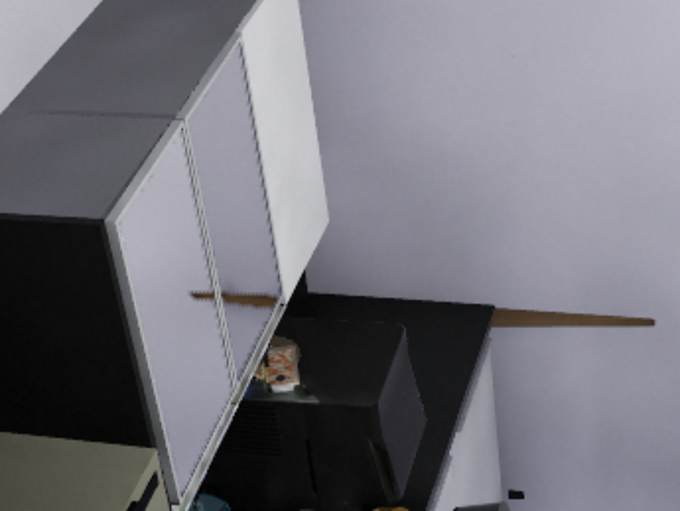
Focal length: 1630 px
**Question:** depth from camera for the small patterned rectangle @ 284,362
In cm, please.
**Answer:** 383

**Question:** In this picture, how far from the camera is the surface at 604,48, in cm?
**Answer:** 413

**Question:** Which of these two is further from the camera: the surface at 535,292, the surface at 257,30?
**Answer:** surface at 535,292

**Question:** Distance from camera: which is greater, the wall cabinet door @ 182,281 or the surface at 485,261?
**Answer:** surface at 485,261

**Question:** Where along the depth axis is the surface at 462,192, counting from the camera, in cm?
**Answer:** 449

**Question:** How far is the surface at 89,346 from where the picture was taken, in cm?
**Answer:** 283

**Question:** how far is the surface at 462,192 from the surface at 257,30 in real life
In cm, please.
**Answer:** 131

